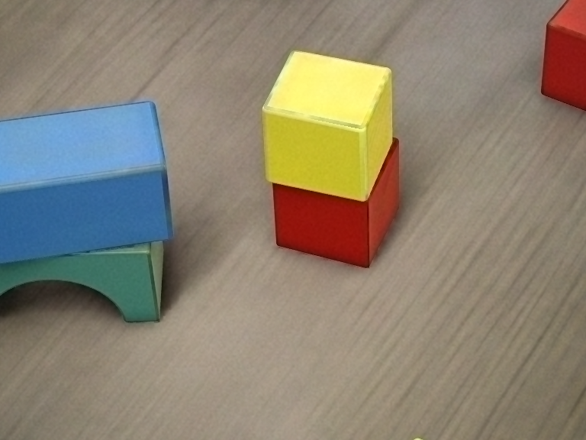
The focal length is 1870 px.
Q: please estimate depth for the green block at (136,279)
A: 54.0 centimetres
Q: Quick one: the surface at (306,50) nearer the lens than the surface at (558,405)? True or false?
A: False
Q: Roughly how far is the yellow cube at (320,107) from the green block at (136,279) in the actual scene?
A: 7.3 centimetres
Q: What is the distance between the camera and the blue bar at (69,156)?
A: 51.9 centimetres
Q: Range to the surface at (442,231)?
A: 57.6 centimetres
